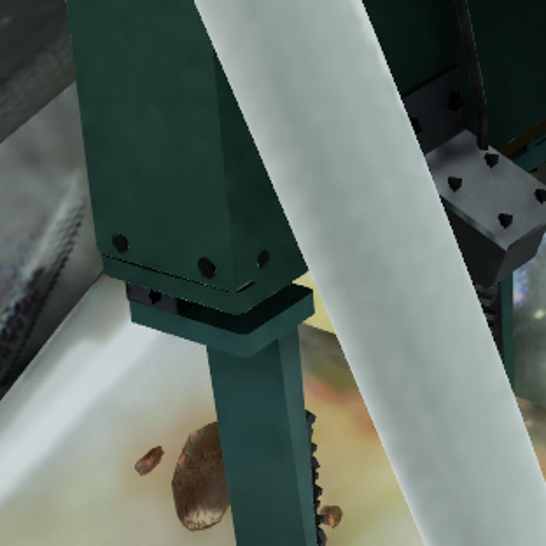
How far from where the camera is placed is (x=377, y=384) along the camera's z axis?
323 millimetres

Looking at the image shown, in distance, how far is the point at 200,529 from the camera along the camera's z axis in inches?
27.35

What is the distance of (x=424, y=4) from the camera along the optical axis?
0.604 m

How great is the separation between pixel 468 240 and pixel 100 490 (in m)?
0.167

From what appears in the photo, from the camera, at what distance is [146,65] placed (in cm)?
56.0

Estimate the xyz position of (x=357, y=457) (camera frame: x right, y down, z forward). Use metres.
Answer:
(0.023, 0.051, 0.687)

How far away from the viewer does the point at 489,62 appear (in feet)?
2.075

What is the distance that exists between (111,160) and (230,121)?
0.039 m

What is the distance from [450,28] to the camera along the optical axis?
24.23 inches

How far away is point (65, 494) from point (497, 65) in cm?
18.9

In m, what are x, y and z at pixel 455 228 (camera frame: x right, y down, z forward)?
(0.045, -0.011, 0.607)

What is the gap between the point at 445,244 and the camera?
31.6 cm

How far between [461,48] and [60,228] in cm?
19.5

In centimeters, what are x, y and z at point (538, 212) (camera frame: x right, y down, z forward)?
(6.5, -1.5, 60.8)

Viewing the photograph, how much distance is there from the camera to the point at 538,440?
663 mm

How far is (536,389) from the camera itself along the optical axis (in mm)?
705
